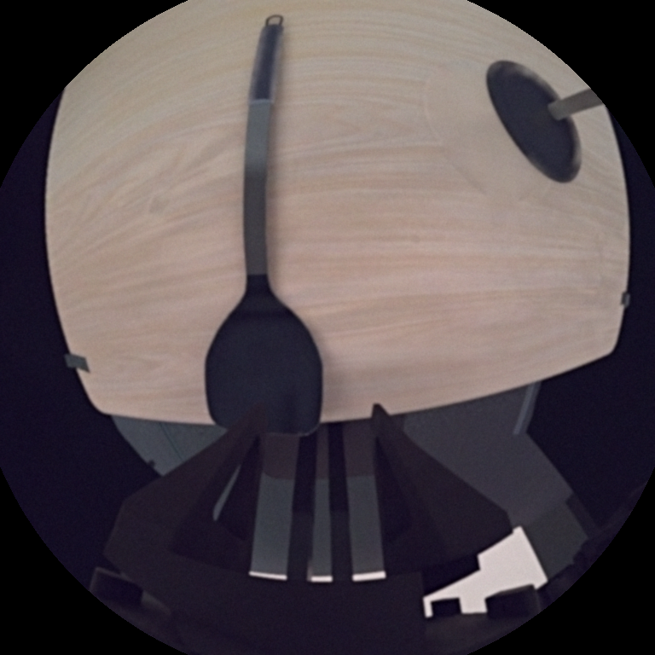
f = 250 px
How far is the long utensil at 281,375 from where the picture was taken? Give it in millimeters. 177mm.
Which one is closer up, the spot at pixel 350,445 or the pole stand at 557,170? The pole stand at 557,170.
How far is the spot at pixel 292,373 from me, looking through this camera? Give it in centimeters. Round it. 18cm.
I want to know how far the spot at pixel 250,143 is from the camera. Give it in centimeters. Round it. 13cm.
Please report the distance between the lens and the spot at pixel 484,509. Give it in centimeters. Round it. 4cm.
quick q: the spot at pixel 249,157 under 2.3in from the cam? No.
